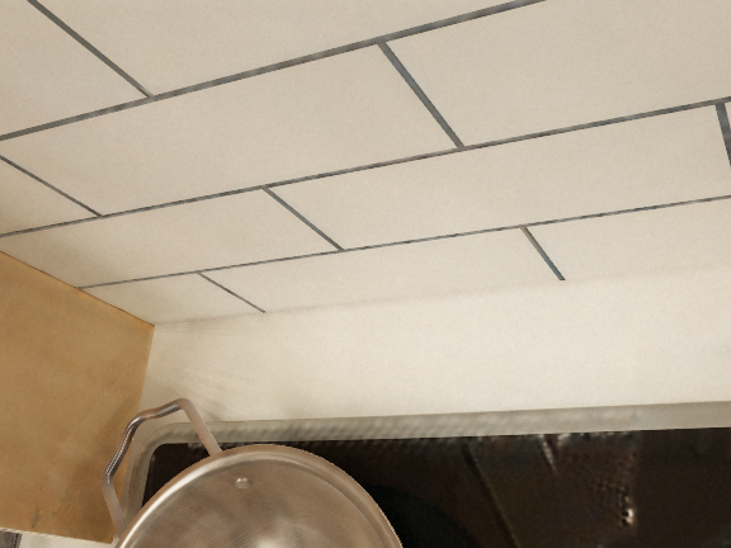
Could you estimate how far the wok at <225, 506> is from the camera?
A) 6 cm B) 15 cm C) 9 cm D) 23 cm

D

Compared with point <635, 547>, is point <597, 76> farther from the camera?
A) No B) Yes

A

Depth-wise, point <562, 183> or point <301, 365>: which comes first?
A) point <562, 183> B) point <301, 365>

A

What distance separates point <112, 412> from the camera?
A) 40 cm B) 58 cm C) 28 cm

C

